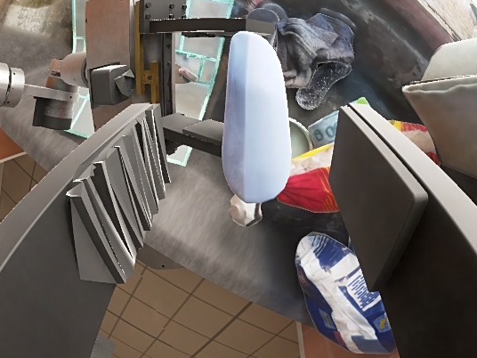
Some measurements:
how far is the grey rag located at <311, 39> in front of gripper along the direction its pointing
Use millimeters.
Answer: That'd be 336 millimeters.
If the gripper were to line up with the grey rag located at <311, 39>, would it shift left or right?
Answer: I'd say right.
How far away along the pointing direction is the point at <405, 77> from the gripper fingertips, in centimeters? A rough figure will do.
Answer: About 34 centimeters.
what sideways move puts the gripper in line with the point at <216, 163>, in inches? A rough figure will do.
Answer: I'd say 3 inches left.
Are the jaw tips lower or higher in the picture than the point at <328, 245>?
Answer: In the picture, the jaw tips appear higher than the point at <328, 245>.
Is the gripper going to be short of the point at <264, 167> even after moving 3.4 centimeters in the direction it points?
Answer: No.
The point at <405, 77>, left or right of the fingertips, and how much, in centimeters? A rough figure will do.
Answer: From here, 26 centimeters right.
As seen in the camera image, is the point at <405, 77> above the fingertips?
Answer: Yes.
